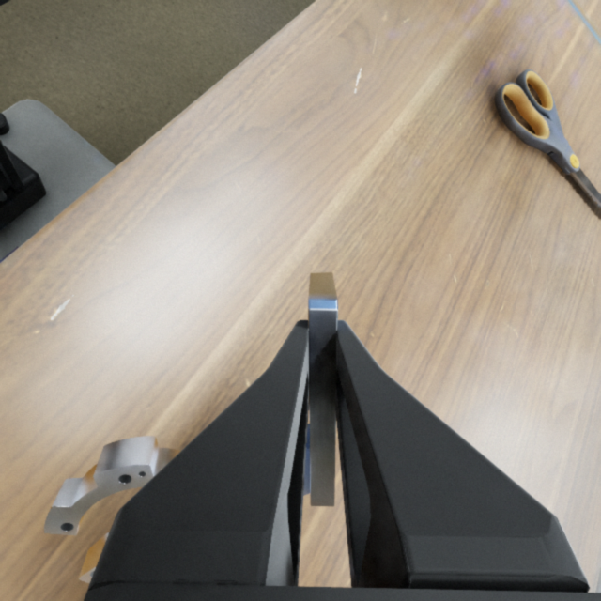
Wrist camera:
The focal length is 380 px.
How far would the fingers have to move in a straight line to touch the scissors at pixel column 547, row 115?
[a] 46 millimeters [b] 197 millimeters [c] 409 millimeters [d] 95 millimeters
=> [c]
